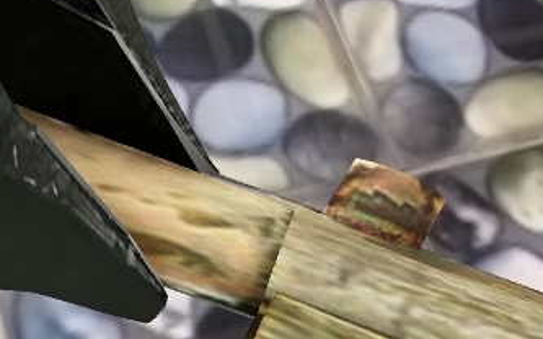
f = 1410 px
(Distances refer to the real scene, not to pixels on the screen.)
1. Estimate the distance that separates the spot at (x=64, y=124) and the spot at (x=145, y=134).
Roughly 20 mm.
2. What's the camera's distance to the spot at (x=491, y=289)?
Roughly 324 mm.
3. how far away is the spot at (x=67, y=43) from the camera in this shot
Roughly 311 mm.
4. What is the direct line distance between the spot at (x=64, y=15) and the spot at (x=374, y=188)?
Roughly 85 mm.
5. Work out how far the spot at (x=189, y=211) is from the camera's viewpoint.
Roughly 322 mm.
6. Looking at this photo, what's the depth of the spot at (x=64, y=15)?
Roughly 303 mm.
